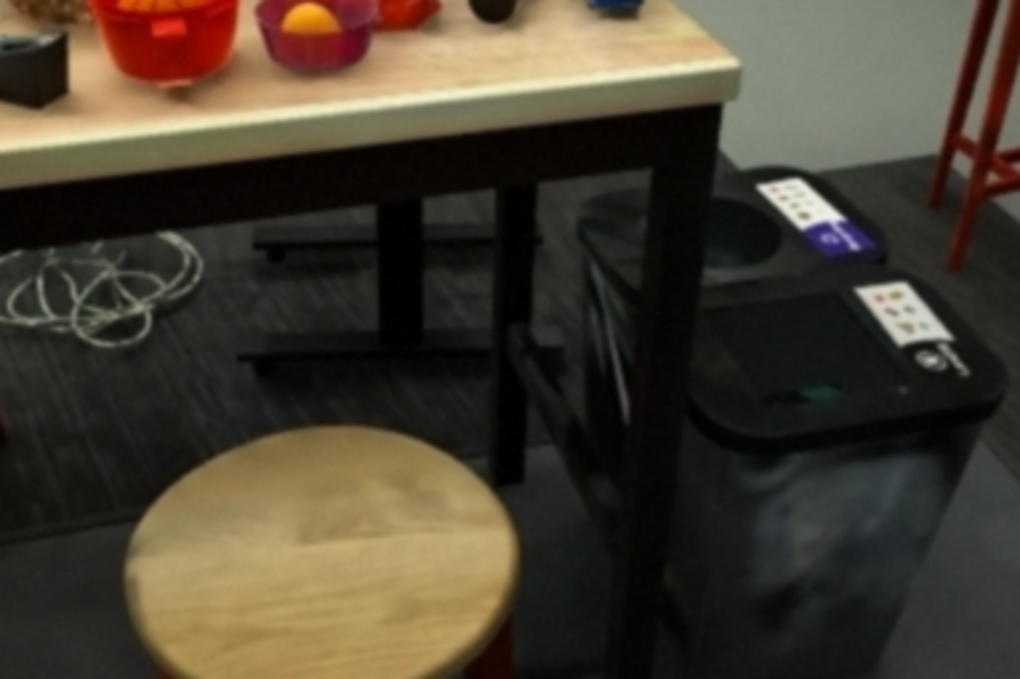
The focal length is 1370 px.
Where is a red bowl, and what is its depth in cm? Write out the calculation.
Pixel: (195, 38)
Opposite edges: (95, 22), (237, 22)
Span in pixels = 237 − 95 = 142 px
Actual span ≈ 12.7 cm
Depth = focal length × actual span ÷ span in pixels = 1370 × 12.7 ÷ 142 = 122.5 cm
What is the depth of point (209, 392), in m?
2.484
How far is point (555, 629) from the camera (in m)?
2.010
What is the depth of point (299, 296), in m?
2.744
